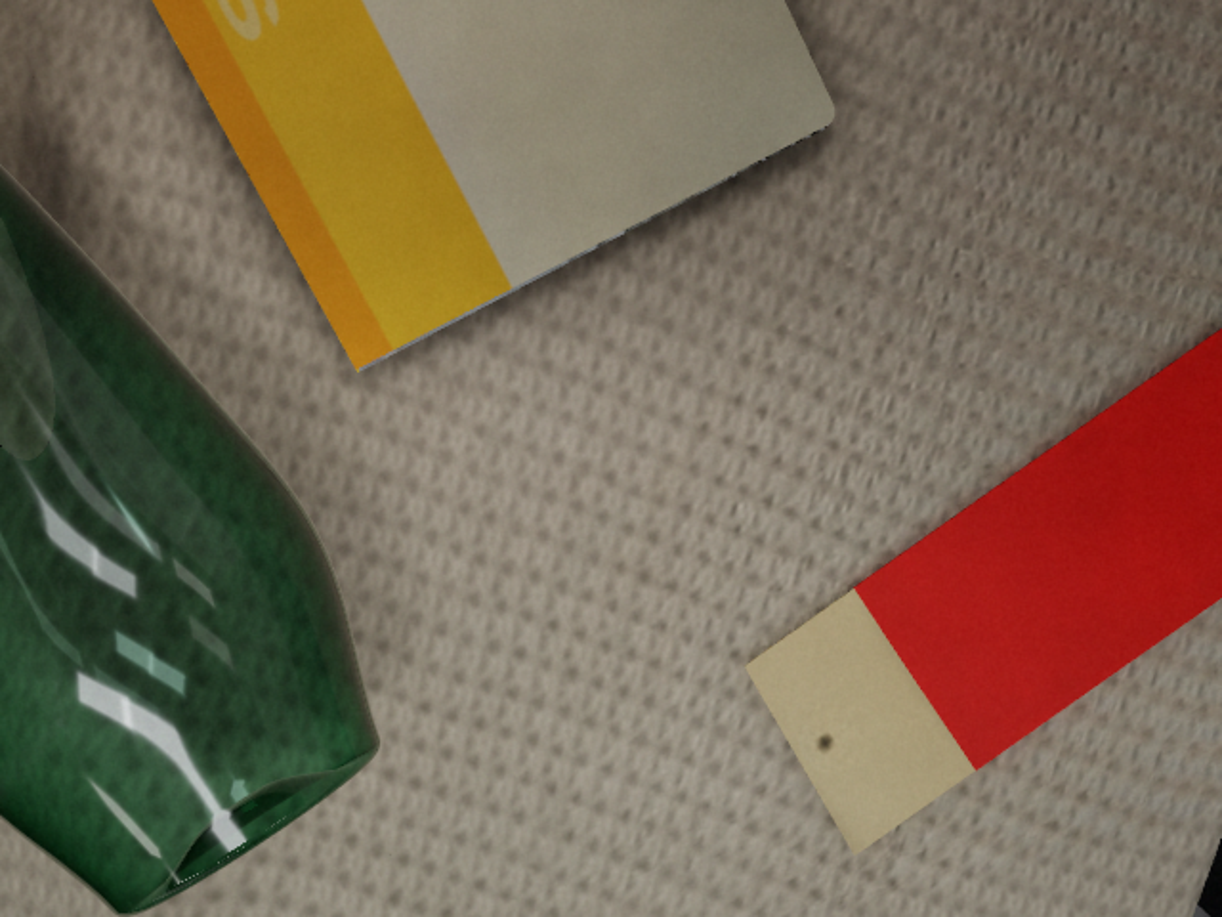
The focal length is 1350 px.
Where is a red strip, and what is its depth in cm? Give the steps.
Pixel: (881, 726)
Endpoints: (974, 502), (1101, 683)
Apparent size = √((1101 − 974)² + (683 − 502)²) = 221 px
Real size ≈ 6.8 cm
Depth = focal length × real size / apparent size = 1350 × 6.8 / 221 = 41.5 cm
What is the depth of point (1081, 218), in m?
0.381
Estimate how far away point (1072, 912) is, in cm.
41.3
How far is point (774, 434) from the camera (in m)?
0.382
